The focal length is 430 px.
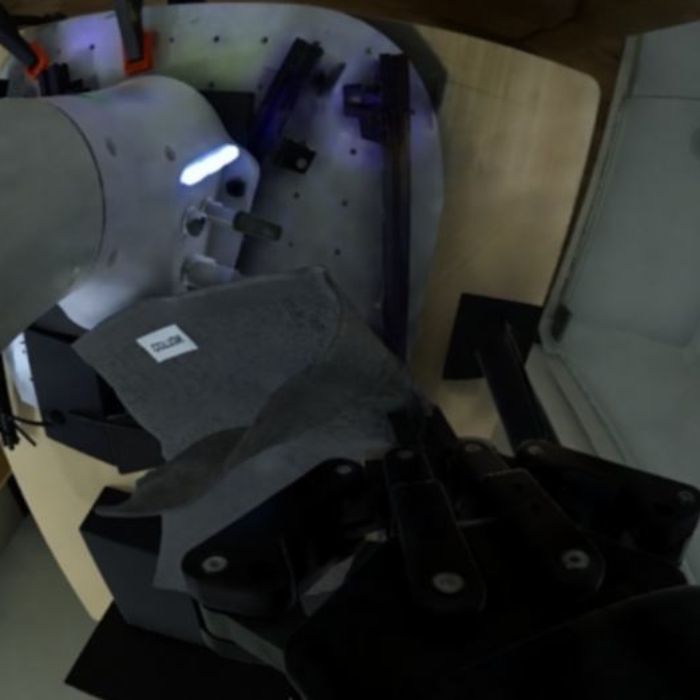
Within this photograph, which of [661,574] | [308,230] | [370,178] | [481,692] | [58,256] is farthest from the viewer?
[308,230]

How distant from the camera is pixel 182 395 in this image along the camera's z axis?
0.302 meters

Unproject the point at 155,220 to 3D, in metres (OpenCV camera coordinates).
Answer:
(-0.109, -0.073, 0.219)

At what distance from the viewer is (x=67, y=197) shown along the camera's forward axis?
0.141 metres

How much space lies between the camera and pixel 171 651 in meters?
0.576

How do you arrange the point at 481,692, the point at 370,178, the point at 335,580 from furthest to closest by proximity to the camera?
the point at 370,178
the point at 335,580
the point at 481,692

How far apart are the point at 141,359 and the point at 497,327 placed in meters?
0.297

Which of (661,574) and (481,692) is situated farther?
(661,574)

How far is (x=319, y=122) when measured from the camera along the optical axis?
0.972 feet

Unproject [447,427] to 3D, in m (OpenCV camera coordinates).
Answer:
(0.033, 0.027, 0.144)

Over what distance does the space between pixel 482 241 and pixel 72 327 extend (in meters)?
0.391

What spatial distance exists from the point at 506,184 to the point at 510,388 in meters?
0.165

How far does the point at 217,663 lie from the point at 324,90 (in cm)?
81.1

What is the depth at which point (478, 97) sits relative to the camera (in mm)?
288

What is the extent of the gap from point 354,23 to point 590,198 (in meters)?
1.069

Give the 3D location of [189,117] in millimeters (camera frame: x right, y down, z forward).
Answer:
(-105, -152, 241)

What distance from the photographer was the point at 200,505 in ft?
0.762

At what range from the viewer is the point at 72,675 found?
0.458 m

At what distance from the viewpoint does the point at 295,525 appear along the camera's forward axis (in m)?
0.093

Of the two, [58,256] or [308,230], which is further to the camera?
[308,230]

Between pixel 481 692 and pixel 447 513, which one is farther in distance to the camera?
pixel 447 513

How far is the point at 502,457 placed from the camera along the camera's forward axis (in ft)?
0.414

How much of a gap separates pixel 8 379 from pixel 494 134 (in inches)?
24.87
